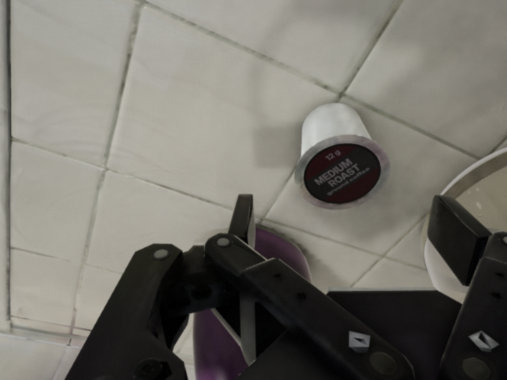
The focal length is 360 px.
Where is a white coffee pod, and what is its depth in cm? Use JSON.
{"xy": [330, 150], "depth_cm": 17.9}
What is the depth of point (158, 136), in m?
0.224
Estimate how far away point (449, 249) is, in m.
0.145
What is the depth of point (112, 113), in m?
0.213
